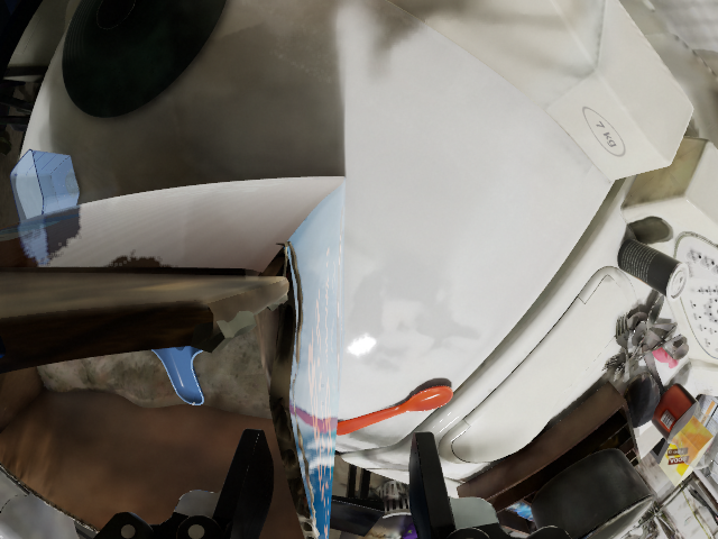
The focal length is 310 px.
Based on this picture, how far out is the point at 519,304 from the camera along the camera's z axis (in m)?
0.308

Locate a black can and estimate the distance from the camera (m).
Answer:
[636,256], 0.254 m

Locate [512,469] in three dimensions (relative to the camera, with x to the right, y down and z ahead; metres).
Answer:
(0.225, 0.294, 0.358)

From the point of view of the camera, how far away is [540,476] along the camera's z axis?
1.194 ft

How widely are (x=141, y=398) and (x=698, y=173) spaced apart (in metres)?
0.568

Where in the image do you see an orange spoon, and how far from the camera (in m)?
(445, 394), 0.339 m

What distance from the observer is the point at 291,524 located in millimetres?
124

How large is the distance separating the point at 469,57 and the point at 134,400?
419mm

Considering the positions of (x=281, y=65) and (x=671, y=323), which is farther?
(x=671, y=323)

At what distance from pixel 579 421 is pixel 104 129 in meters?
0.704

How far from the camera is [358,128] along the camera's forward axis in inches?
10.01

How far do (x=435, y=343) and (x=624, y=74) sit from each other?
1.080 feet

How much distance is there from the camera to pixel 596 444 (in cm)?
33.0

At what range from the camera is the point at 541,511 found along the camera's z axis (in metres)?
0.315

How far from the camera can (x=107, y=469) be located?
0.132m

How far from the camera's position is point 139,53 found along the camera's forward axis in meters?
0.205

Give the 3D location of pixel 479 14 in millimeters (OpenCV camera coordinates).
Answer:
(98, -208, 184)

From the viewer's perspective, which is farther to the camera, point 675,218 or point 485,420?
point 485,420

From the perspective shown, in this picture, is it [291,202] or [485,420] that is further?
[485,420]
